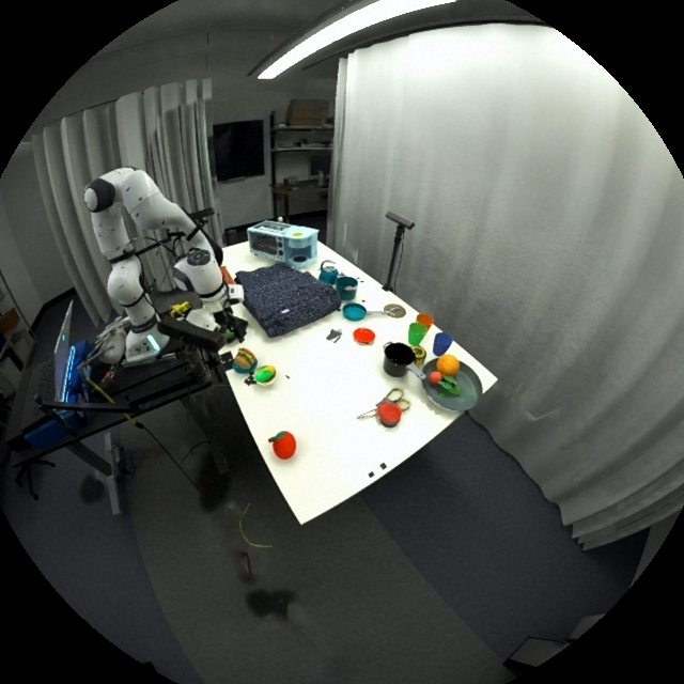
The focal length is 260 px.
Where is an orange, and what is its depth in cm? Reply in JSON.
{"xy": [445, 369], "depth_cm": 90.2}
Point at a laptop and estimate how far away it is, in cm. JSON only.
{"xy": [50, 375], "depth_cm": 61.1}
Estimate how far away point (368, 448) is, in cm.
74.3
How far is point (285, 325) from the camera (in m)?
1.051
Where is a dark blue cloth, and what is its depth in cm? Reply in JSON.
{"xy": [289, 306], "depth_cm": 110.1}
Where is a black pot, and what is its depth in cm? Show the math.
Position in the image: (401, 356)
Endpoints: (403, 377), (405, 344)
Size in the image = sqrt((405 - 403)^2 + (377 - 344)^2) = 33 px
Actual size ≈ 12.7 cm
Depth = focal length * actual size / size in the image = 260 * 12.7 / 33 = 100.1 cm
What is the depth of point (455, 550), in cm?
102.9
